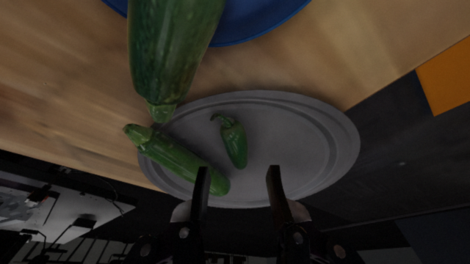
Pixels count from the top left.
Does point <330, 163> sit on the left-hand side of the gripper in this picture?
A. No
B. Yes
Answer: A
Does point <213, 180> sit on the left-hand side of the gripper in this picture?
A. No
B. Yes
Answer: B
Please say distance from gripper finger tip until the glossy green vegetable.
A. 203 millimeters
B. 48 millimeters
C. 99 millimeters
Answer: B
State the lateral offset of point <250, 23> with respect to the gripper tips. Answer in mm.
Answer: Right by 8 millimeters
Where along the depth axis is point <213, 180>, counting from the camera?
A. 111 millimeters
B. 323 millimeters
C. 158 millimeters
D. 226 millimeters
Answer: D
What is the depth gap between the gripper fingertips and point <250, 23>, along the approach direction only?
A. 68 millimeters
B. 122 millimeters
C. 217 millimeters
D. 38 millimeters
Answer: A
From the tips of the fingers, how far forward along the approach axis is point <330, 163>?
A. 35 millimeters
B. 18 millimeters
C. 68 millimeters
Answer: C
